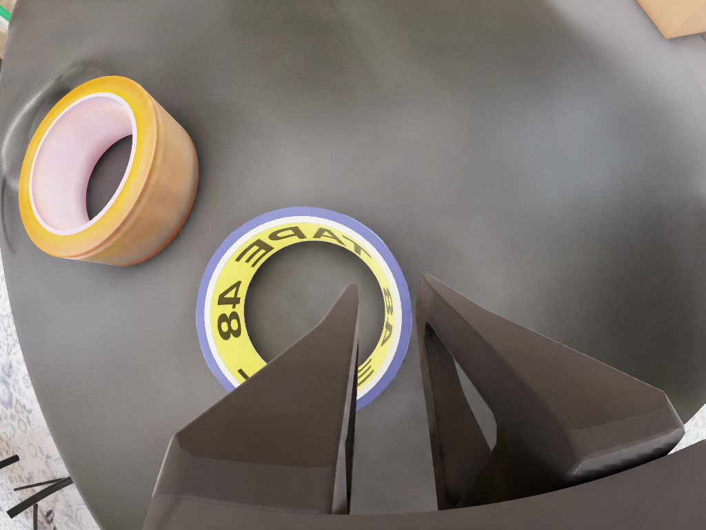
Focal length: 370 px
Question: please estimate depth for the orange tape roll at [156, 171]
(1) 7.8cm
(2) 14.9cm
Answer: (2)

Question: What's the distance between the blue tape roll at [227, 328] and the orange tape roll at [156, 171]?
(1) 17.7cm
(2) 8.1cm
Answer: (2)

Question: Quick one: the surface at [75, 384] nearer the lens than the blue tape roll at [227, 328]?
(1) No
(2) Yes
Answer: (1)

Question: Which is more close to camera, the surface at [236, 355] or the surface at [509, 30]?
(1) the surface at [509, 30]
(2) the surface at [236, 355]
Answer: (2)

